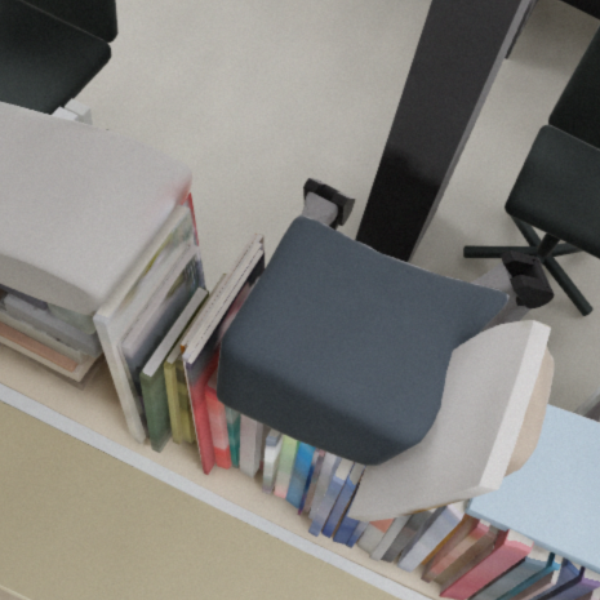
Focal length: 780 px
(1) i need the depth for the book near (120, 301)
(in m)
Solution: 0.98 m
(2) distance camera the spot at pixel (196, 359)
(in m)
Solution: 0.97 m
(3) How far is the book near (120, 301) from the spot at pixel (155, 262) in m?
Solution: 0.08 m
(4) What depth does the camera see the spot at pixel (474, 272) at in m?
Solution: 3.10 m
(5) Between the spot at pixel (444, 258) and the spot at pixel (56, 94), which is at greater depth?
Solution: the spot at pixel (444, 258)
